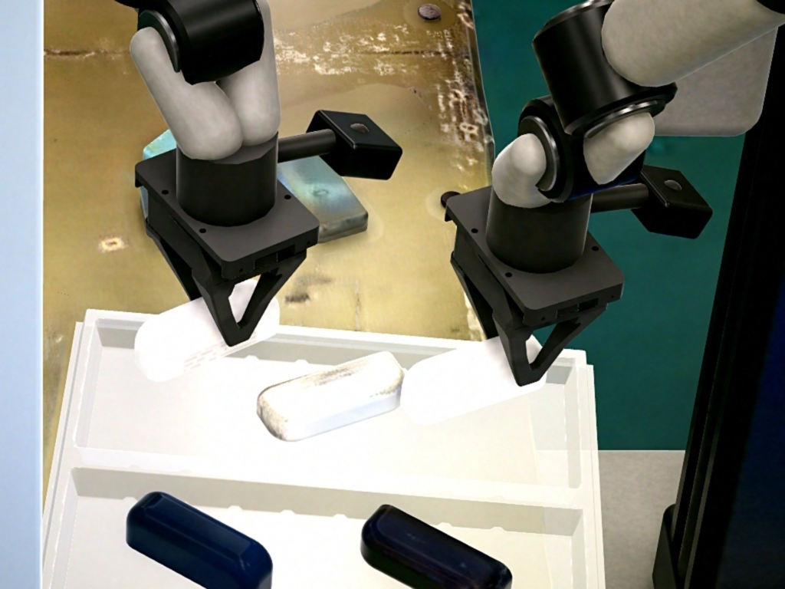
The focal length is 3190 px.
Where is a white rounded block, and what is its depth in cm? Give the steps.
Position in the image: (292, 399)
Opposite edges: (323, 369), (341, 427)
Size in pixels = sqrt((341 - 323)**2 + (427 - 369)**2) = 61 px
Actual size ~ 3.6 cm
Depth = focal length * actual size / size in pixels = 3190 * 3.6 / 61 = 188.3 cm
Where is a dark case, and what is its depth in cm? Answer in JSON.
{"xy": [418, 567], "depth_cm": 178.9}
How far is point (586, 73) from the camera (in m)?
1.662
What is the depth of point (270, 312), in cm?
187.6
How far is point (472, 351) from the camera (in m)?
1.868
